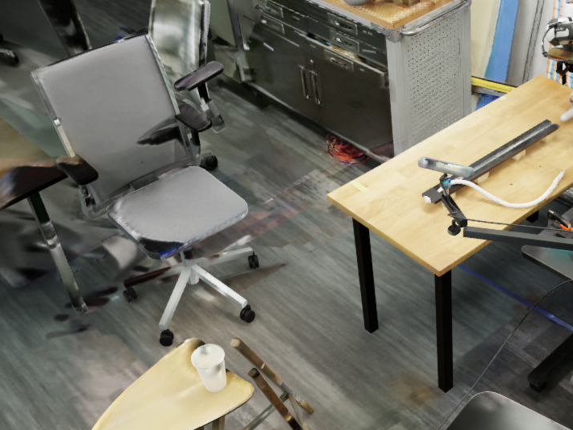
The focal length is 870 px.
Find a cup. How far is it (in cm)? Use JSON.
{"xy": [210, 353], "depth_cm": 254.2}
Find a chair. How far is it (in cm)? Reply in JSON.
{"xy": [115, 114], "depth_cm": 356.6}
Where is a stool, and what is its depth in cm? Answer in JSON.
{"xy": [172, 390], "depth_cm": 256.0}
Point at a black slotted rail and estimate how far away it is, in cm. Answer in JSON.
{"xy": [533, 135], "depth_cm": 337.8}
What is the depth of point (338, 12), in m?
4.015
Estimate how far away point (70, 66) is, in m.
3.421
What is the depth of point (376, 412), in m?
3.378
